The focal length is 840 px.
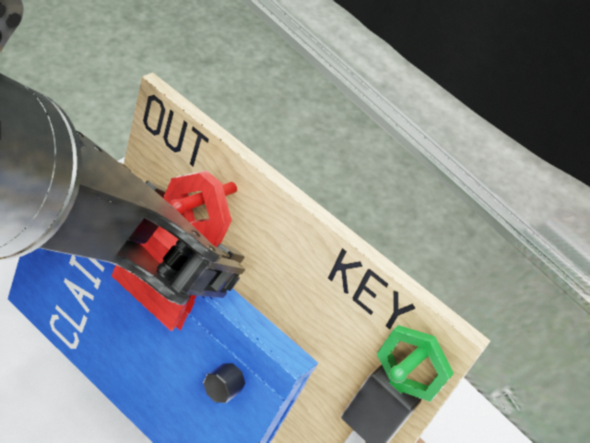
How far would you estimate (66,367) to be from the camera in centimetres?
53.1

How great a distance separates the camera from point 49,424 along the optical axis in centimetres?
50.8

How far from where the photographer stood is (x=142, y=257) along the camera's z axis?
13.47 inches

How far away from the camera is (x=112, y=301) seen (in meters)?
0.439

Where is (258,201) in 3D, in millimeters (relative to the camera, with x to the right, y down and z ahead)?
(-18, -10, 411)

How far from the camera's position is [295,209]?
39.7 centimetres

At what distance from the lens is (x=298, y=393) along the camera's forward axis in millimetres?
405

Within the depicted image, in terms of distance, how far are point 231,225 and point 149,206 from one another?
11.2 cm

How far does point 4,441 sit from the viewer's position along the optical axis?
0.498m

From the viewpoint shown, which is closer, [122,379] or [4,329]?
[122,379]

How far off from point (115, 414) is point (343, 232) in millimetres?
218

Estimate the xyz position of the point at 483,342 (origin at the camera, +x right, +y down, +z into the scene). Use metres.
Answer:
(0.082, 0.053, 0.364)

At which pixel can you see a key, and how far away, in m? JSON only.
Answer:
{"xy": [399, 401], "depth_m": 0.389}

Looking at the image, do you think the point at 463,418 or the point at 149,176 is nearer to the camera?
the point at 149,176

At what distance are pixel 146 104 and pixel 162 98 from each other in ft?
0.047

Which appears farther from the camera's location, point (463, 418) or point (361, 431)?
point (463, 418)

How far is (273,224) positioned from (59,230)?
0.497 ft

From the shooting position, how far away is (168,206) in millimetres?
353
